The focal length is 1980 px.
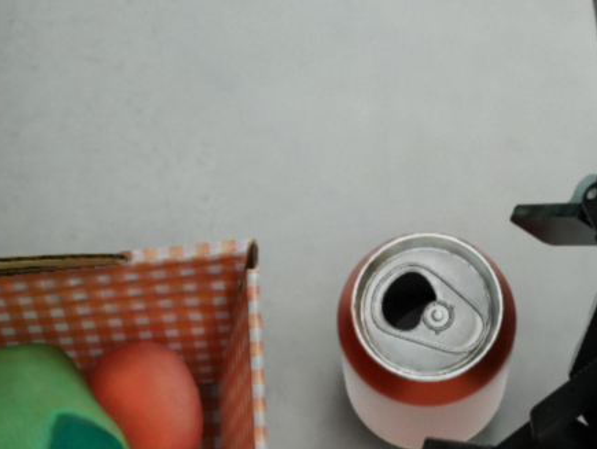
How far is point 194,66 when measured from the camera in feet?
2.84

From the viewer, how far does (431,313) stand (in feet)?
2.32

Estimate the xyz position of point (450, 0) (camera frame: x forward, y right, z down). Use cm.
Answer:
(86.7, 6.7, -9.8)

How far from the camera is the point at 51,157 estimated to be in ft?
2.81

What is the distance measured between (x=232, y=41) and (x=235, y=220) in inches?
3.21

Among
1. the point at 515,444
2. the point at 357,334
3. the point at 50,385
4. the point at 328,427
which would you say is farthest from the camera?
the point at 328,427

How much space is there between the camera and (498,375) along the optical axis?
0.72 meters

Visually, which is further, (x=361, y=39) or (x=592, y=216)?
(x=361, y=39)

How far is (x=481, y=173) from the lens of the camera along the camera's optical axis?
2.768 ft

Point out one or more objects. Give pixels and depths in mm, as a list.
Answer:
- red soda can (401, 334): 706 mm
- green toy fruit (22, 442): 740 mm

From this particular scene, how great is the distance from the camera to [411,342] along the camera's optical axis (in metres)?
0.70

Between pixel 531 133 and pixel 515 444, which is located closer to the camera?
pixel 515 444

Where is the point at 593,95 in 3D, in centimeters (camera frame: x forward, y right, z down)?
(85.1, 12.7, -5.5)

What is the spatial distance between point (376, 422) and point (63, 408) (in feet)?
0.40

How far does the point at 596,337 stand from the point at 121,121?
0.29m

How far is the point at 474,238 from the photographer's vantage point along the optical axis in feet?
2.74

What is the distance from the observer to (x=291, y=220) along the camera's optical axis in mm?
843

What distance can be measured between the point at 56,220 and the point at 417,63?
169mm
